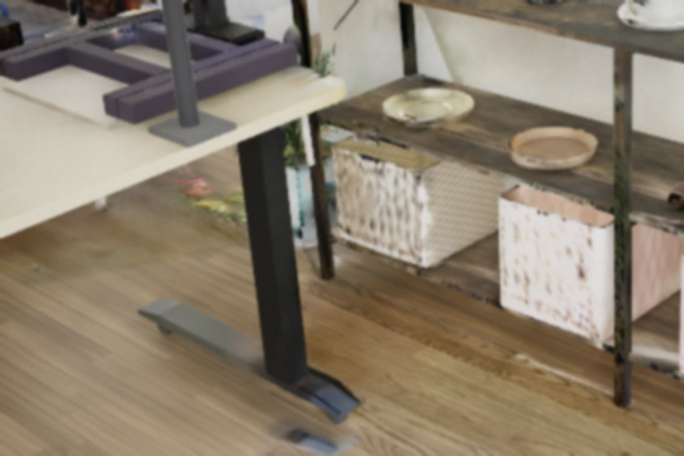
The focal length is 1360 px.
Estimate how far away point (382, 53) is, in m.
3.342
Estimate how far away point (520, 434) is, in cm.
261.0
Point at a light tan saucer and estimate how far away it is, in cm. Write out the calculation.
Location: (573, 141)
Edge pixels: (508, 148), (596, 148)
Size in the image = 596 - 508 = 88 px
Real size ~ 17.6 cm
Distance = focal length * real size / size in the image = 1360 * 17.6 / 88 = 272.0 cm
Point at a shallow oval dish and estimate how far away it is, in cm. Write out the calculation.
Location: (404, 110)
Edge pixels: (381, 108), (471, 108)
Size in the image = 471 - 381 = 90 px
Real size ~ 19.9 cm
Distance = focal length * real size / size in the image = 1360 * 19.9 / 90 = 300.7 cm
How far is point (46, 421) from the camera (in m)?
2.762
